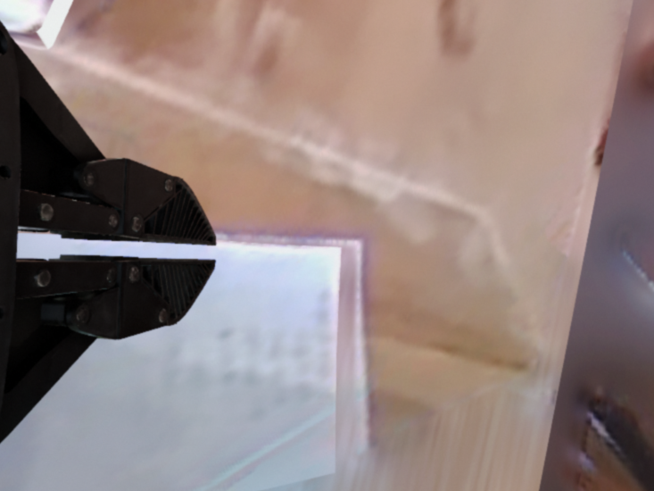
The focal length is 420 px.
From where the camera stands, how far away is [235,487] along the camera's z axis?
222 mm

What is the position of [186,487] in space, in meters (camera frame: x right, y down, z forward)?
(-0.073, 0.125, 0.214)

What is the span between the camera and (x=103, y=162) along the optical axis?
11.7 cm

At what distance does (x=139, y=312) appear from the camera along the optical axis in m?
0.14

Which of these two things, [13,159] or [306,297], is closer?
[13,159]

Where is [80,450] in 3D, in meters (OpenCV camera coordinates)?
(-0.118, 0.098, 0.199)

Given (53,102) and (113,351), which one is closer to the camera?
(53,102)

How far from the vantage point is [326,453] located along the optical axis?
23.9 centimetres

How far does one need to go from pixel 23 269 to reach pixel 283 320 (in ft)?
0.49

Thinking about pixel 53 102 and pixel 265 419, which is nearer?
pixel 53 102

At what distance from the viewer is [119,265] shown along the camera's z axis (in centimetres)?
12.7

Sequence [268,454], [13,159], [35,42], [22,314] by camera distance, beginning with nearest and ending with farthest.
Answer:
[13,159], [22,314], [35,42], [268,454]

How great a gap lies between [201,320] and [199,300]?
1.1 cm

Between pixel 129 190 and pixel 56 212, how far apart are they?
0.104 feet

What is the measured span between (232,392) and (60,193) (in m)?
0.14

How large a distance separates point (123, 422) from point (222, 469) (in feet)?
0.19

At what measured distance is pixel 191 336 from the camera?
0.21 metres

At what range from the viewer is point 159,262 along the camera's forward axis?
5.79 inches

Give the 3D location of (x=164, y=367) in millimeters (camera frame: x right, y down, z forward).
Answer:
(-82, 62, 210)

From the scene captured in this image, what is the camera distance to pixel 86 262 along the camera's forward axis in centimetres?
11.0

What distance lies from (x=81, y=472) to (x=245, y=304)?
0.11m

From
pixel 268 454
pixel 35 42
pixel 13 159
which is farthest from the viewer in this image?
pixel 268 454

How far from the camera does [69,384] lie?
0.649 feet
